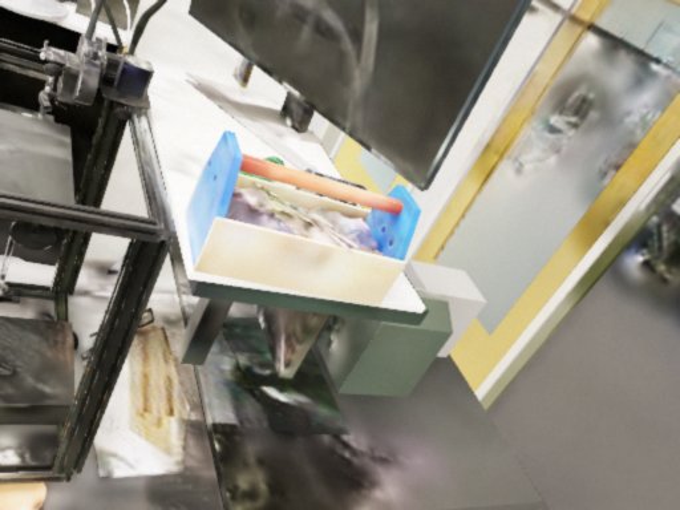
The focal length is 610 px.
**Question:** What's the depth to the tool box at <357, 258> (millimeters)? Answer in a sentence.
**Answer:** That's 709 millimeters.

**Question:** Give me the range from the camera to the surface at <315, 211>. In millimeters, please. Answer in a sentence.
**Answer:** I'd estimate 759 millimeters.

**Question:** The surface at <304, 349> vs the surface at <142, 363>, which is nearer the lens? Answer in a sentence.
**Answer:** That's the surface at <304, 349>.

